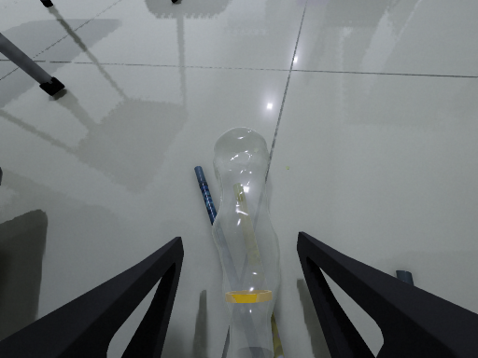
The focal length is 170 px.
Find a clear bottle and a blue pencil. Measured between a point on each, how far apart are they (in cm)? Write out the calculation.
Clear bottle: at (242, 204), depth ≈ 12.2 cm
Blue pencil: at (206, 198), depth ≈ 17.0 cm
Offset in the image plane ≈ 3.4 cm
Depth offset = 17.0 − 12.2 = 4.8 cm
Distance = √(offset in the image plane² + depth offset²) = √(3.4² + 4.8²) = 5.9 cm
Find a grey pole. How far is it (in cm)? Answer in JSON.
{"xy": [46, 80], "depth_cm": 29.4}
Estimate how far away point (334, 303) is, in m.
0.08
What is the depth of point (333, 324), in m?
0.08
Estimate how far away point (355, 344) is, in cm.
7.3
